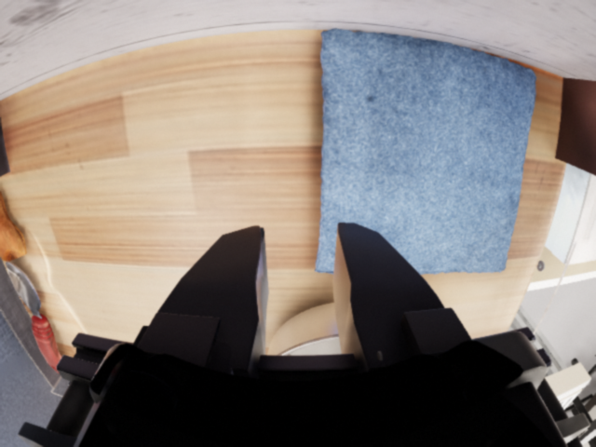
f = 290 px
Between point (483, 416) and the blue cloth located at (416, 136), the one lying at greater depth is the blue cloth located at (416, 136).
In this photo, of the spoon located at (21, 287) and point (10, 221), the more distant one is the spoon located at (21, 287).
Point (360, 76) lies at roughly ten centimetres from the camera.
The blue cloth located at (416, 136) lies at a distance from the spoon located at (21, 287) of about twenty-nine centimetres.
For point (399, 194) versus point (230, 293), the deeper object is point (399, 194).
Along the camera's viewing axis, point (488, 220) is thirteen centimetres out.
